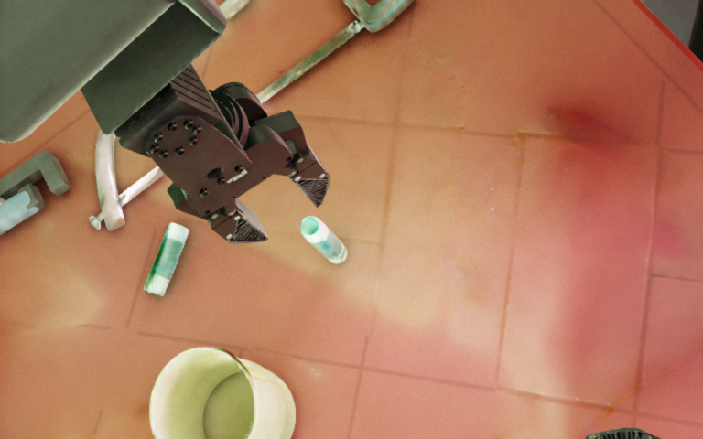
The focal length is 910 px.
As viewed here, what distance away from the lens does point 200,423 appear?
33.24 inches

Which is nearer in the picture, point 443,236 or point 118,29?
point 118,29

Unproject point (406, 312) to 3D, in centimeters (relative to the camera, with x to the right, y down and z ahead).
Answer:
(5.1, 8.6, 83.8)

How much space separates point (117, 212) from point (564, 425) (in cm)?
48.8

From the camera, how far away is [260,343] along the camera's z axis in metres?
0.864

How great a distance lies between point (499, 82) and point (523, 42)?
4.8cm

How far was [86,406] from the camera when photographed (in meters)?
0.888

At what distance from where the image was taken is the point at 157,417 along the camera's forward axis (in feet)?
2.521

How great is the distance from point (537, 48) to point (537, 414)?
352 millimetres

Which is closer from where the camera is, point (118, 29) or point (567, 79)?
point (118, 29)

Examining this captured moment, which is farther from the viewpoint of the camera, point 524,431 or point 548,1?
point 548,1

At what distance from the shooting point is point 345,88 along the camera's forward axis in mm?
922

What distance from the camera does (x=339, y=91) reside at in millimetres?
923

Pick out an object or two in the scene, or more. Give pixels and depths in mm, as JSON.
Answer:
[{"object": "pipe nipple", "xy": [322, 243], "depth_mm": 803}, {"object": "hacksaw", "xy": [383, 16], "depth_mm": 916}]

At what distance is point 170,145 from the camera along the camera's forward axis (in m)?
0.496

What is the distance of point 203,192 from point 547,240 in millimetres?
386

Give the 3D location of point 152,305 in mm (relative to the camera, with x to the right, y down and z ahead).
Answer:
(-199, 85, 903)

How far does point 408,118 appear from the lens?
89.5 cm
